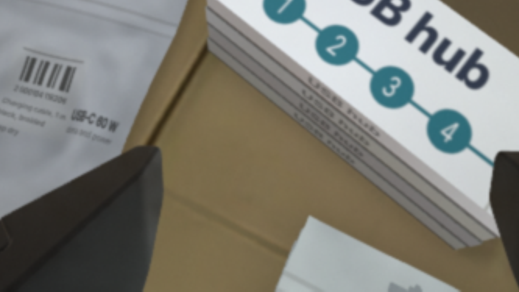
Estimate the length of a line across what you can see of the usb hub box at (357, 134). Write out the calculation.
Physical size ≈ 16.7 cm
Edge pixels: (205, 13), (487, 238)
Apparent size = √((487 − 205)² + (238 − 13)²) = 361 px
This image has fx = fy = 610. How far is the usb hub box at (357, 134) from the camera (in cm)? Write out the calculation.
Distance = focal length × physical size / apparent size = 610 × 16.7 / 361 = 28.2 cm
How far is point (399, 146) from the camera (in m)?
0.260
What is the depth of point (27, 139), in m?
0.311
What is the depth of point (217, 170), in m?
0.321
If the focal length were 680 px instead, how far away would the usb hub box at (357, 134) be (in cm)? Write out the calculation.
Distance = focal length × physical size / apparent size = 680 × 16.7 / 361 = 31.5 cm
